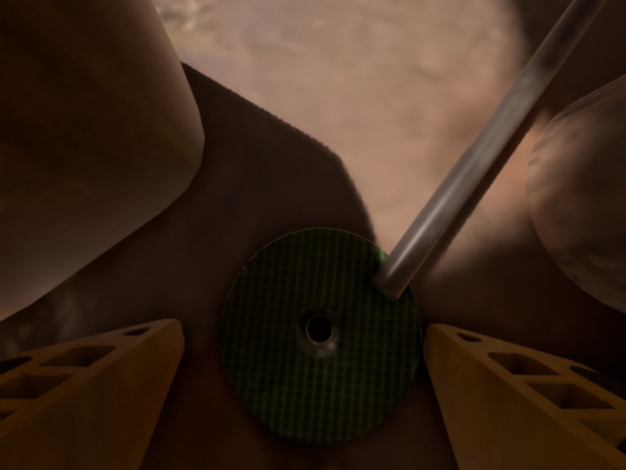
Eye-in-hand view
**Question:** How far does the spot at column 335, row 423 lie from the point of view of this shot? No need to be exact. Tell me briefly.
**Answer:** Around 4 inches.

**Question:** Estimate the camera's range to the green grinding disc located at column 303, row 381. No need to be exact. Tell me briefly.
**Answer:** Estimated at 4 inches.

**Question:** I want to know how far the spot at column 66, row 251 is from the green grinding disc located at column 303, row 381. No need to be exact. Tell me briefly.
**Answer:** Approximately 3 inches.

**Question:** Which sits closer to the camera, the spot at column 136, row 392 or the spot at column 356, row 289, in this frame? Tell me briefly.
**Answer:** The spot at column 136, row 392 is nearer the lens.

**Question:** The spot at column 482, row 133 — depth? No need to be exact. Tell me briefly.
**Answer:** 4 inches from the camera.

